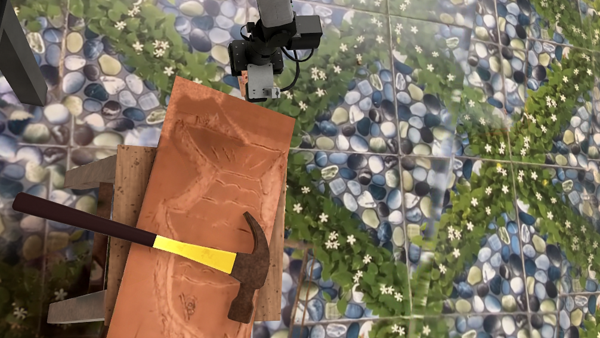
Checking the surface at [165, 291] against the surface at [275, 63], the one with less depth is the surface at [165, 291].
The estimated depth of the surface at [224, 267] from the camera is 60 centimetres.
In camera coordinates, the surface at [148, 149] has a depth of 64 centimetres.
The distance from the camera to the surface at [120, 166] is 62 centimetres.
